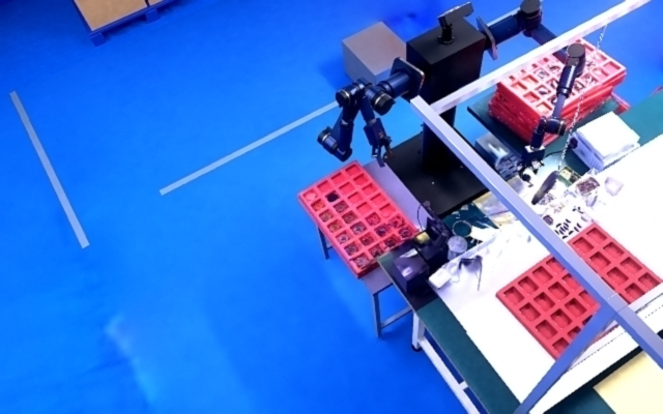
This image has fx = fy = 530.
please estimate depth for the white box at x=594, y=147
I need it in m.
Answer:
2.37 m
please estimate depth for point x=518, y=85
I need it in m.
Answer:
2.65 m
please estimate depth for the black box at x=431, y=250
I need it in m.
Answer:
2.19 m
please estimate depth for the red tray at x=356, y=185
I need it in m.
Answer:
2.63 m
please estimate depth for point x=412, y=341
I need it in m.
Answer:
2.79 m
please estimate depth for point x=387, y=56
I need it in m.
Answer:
3.64 m
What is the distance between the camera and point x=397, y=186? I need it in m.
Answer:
2.67 m
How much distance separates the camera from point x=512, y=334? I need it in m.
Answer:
2.01 m
